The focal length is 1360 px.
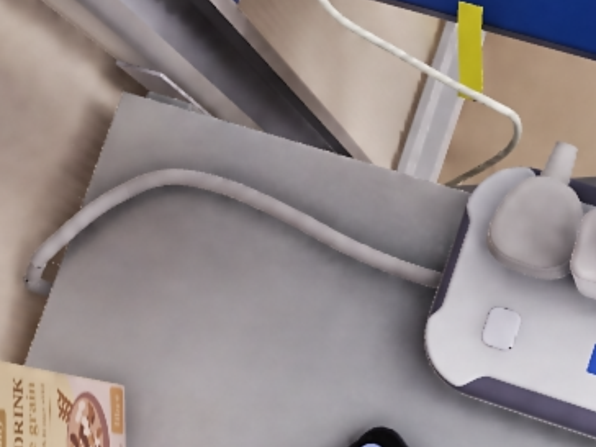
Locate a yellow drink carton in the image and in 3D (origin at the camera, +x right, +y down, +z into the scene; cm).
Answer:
(9, 433), at (-9.9, 7.2, 47.6)

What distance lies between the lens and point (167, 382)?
58.1 centimetres

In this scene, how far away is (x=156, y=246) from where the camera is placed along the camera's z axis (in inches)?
23.39

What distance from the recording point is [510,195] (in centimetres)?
51.3

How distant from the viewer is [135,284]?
1.946 feet

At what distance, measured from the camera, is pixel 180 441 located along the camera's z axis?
57.5cm

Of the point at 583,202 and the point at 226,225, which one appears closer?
the point at 583,202

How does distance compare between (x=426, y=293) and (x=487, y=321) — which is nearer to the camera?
(x=487, y=321)

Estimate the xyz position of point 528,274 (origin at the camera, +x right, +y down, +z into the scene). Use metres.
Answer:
(0.088, 0.019, 0.518)

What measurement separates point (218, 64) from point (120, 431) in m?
0.237

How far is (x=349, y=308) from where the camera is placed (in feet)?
1.861

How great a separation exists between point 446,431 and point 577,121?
0.780m

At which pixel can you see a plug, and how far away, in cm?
(546,236), 50.6 cm

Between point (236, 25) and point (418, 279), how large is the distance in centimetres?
18.8

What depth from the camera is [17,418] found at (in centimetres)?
48.3

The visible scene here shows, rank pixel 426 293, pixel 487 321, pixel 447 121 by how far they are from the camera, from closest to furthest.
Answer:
pixel 487 321, pixel 426 293, pixel 447 121

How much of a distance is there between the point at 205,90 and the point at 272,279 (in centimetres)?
12.2

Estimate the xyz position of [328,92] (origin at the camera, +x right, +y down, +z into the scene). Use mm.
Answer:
(21, -91, 948)

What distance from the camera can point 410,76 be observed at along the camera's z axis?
45.00 inches
